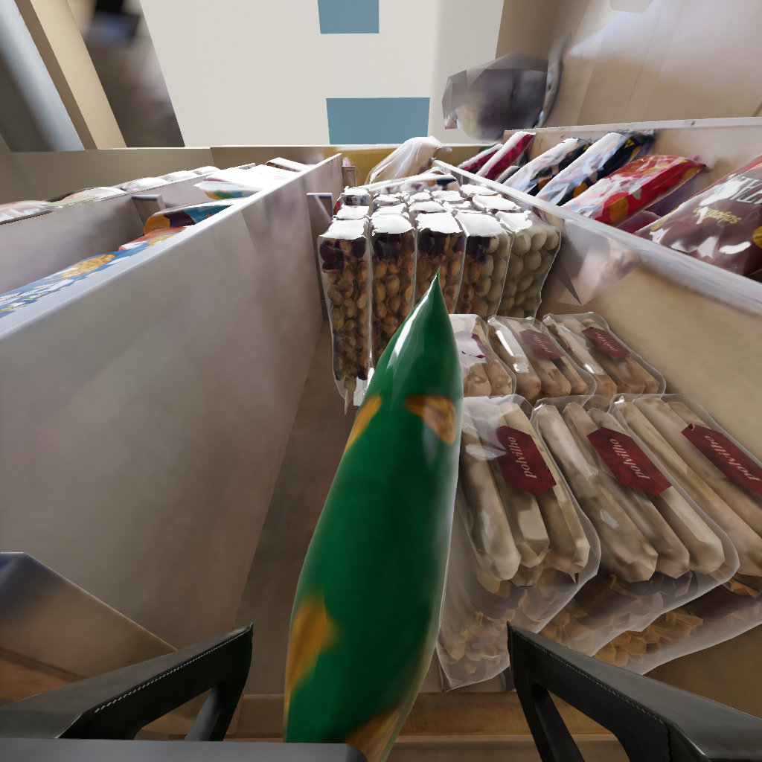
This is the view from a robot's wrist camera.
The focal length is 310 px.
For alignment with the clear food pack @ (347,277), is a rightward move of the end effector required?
nope
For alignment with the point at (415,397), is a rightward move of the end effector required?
yep
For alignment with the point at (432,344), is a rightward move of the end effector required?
yep
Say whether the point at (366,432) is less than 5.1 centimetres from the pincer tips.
nope
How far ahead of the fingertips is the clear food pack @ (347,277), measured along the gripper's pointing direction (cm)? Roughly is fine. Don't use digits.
twenty centimetres
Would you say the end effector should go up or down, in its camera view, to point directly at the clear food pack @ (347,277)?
up
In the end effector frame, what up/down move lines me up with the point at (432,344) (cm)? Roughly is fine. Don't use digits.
up by twelve centimetres
